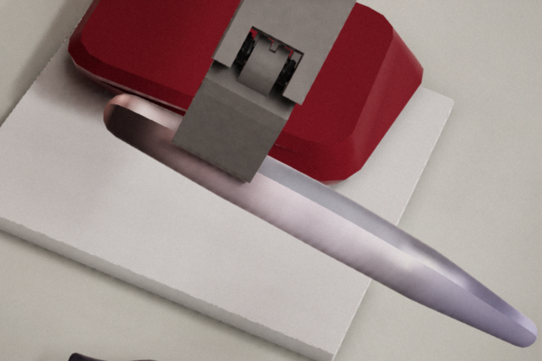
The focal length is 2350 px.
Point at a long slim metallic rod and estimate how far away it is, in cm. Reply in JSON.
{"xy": [292, 189], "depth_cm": 91.0}
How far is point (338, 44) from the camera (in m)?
1.227
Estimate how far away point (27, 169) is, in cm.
113.3
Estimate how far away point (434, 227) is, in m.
1.186
